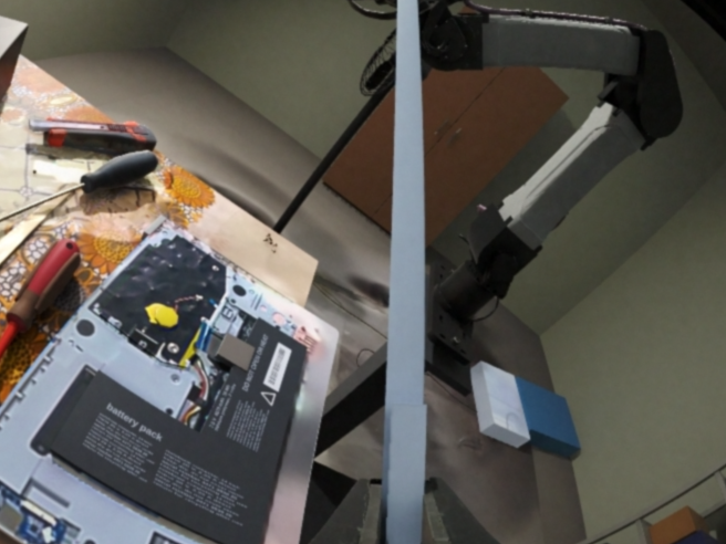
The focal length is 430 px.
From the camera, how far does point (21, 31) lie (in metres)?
0.312

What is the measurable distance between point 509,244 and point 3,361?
506 millimetres

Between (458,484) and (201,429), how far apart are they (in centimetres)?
178.3

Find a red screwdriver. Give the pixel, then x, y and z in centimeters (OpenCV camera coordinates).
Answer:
(64, 253), at (-22.5, -1.5, 27.3)

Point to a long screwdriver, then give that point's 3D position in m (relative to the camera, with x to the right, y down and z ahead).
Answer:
[120,176], at (-0.241, -0.096, 0.378)

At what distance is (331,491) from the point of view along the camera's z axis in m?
0.740

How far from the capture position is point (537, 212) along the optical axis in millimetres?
474

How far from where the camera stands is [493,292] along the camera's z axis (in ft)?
1.724

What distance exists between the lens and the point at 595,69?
381mm

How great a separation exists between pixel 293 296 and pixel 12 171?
0.325 metres

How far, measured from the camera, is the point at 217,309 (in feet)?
1.193

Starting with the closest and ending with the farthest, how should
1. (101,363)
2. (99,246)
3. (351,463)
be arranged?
(101,363) < (99,246) < (351,463)

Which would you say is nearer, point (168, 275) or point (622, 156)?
point (168, 275)

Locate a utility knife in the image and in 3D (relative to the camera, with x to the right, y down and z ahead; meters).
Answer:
[93,131], at (-0.298, -0.157, 0.399)

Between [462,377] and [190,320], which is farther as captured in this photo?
[462,377]

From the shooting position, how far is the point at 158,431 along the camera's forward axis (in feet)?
0.814

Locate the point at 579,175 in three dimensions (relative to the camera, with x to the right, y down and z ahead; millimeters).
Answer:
(247, -112, 447)

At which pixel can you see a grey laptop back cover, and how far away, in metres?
(403, 485), 0.077 metres

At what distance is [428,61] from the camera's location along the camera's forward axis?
37.8cm

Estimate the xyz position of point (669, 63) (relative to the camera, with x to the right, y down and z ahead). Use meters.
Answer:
(0.324, -0.225, 0.344)

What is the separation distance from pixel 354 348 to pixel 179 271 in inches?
65.93
